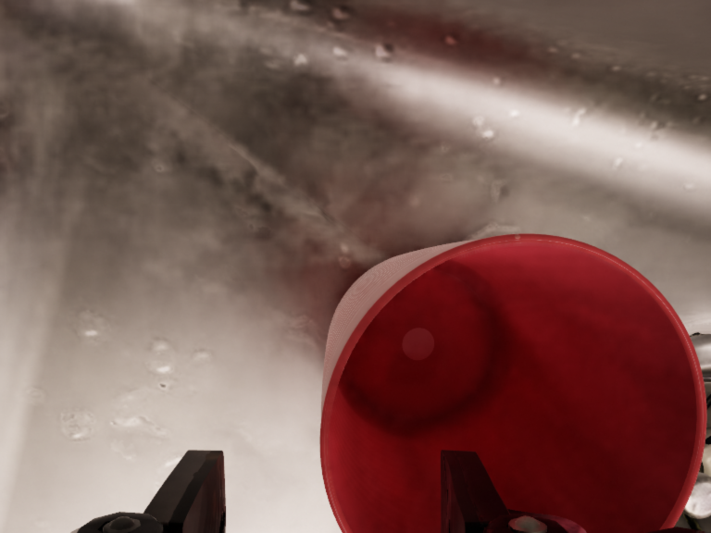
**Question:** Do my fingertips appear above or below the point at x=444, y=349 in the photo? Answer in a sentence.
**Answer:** In the photo, the fingertips are below the point at x=444, y=349.

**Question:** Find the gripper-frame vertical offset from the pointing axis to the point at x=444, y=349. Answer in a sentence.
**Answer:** It's 1.7cm up.

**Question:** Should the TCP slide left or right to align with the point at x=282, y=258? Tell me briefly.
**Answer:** The point at x=282, y=258? left.

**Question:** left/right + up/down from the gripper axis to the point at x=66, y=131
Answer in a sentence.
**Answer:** You'd move 7.6cm to the left and 8.1cm up.

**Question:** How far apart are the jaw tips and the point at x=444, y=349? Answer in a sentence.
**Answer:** I estimate 8.4cm.

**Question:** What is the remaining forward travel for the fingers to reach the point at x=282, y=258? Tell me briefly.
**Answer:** Approx. 6.8cm.

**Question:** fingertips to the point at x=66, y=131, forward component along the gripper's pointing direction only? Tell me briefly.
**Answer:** Still 5.7cm.

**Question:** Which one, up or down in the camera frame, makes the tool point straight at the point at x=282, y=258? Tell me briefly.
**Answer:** Up, in its own frame.

